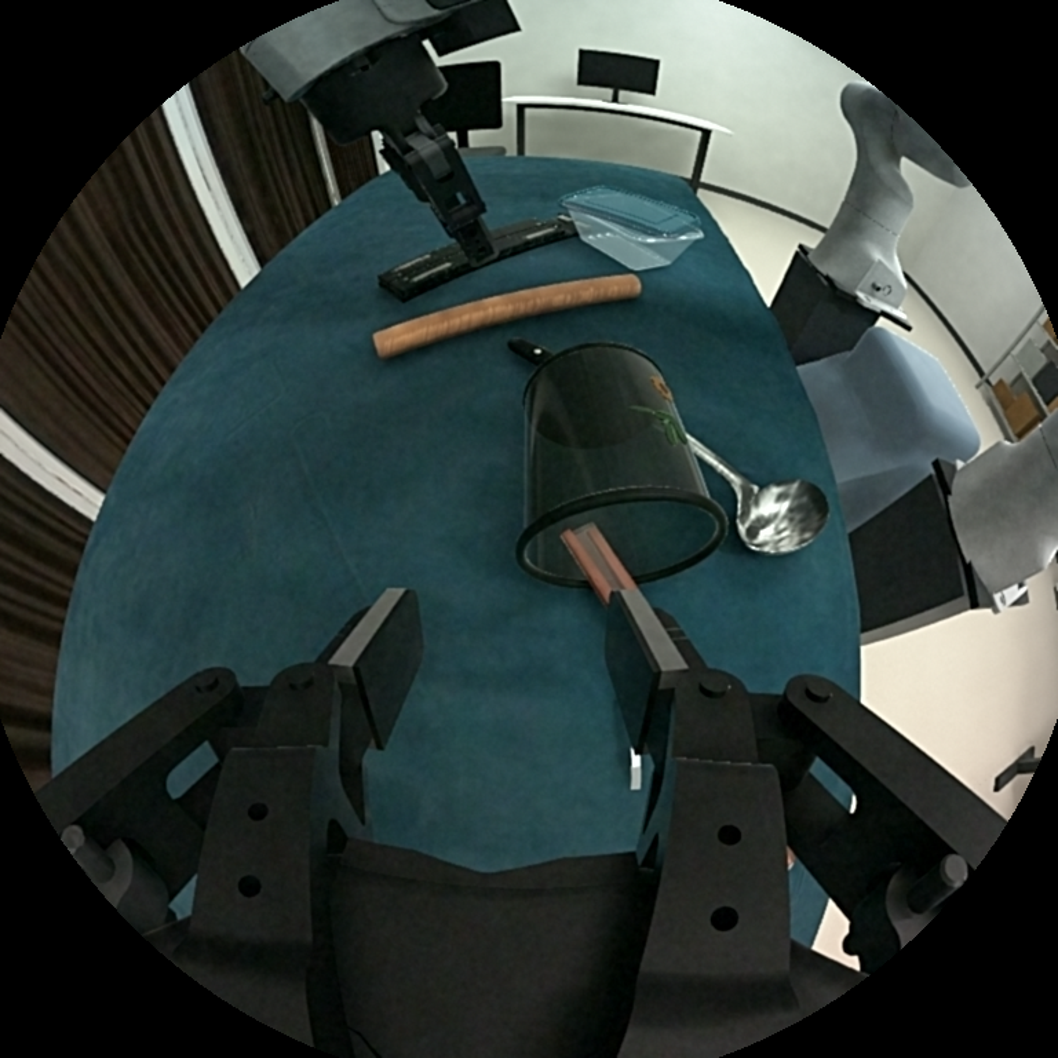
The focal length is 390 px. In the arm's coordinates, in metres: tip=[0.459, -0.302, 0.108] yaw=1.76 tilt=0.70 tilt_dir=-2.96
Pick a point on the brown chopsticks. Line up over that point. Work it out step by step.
Brown chopsticks: pixel (583, 546)
Where the gripper would land: (520, 662)
Offset right in the image: about 0.034 m
Offset up in the image: about 0.060 m
Image right, in the arm's axes = (cos(yaw), sin(yaw)) = (cos(1.76), sin(1.76)) = (-0.188, 0.982)
Image up, in the arm's axes = (-sin(yaw), cos(yaw)) = (-0.982, -0.188)
Move = offset right * image right + offset up * image up = 0.034 * (-0.188, 0.982) + 0.060 * (-0.982, -0.188) = (-0.065, 0.022) m
New position = tip + move = (0.459, -0.302) + (-0.065, 0.022) = (0.394, -0.280) m
Length of the move = sqrt((-0.065)^2 + 0.022^2) = 0.069 m
Lined up already (within 0.02 m)? 0.069 >= 0.02, so no
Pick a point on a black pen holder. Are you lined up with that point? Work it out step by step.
Black pen holder: pixel (590, 413)
Where the gripper would land: (520, 662)
Offset right in the image: about 0.030 m
Offset up in the image: about 0.091 m
Image right, in the arm's axes = (cos(yaw), sin(yaw)) = (cos(1.76), sin(1.76)) = (-0.188, 0.982)
Image up, in the arm's axes = (-sin(yaw), cos(yaw)) = (-0.982, -0.188)
Move = offset right * image right + offset up * image up = 0.030 * (-0.188, 0.982) + 0.091 * (-0.982, -0.188) = (-0.095, 0.012) m
New position = tip + move = (0.459, -0.302) + (-0.095, 0.012) = (0.364, -0.290) m
Length of the move = sqrt((-0.095)^2 + 0.012^2) = 0.096 m
Lined up (within 0.02 m)? 0.096 >= 0.02, so no
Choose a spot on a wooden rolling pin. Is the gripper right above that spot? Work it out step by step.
Wooden rolling pin: pixel (386, 338)
Where the gripper would land: (520, 662)
Offset right in the image: about -0.109 m
Offset up in the image: about 0.235 m
Image right, in the arm's axes = (cos(yaw), sin(yaw)) = (cos(1.76), sin(1.76)) = (-0.188, 0.982)
Image up, in the arm's axes = (-sin(yaw), cos(yaw)) = (-0.982, -0.188)
Move = offset right * image right + offset up * image up = -0.109 * (-0.188, 0.982) + 0.235 * (-0.982, -0.188) = (-0.210, -0.151) m
New position = tip + move = (0.459, -0.302) + (-0.210, -0.151) = (0.249, -0.453) m
Length of the move = sqrt((-0.210)^2 + (-0.151)^2) = 0.259 m
Lined up (within 0.02 m)? 0.259 >= 0.02, so no
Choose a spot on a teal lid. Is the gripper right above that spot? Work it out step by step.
Teal lid: pixel (638, 214)
Where the gripper would land: (520, 662)
Offset right in the image: about 0.122 m
Offset up in the image: about 0.415 m
Image right, in the arm's axes = (cos(yaw), sin(yaw)) = (cos(1.76), sin(1.76)) = (-0.188, 0.982)
Image up, in the arm's axes = (-sin(yaw), cos(yaw)) = (-0.982, -0.188)
Move = offset right * image right + offset up * image up = 0.122 * (-0.188, 0.982) + 0.415 * (-0.982, -0.188) = (-0.430, 0.042) m
New position = tip + move = (0.459, -0.302) + (-0.430, 0.042) = (0.029, -0.260) m
Length of the move = sqrt((-0.430)^2 + 0.042^2) = 0.432 m
Lined up (within 0.02 m)? 0.432 >= 0.02, so no
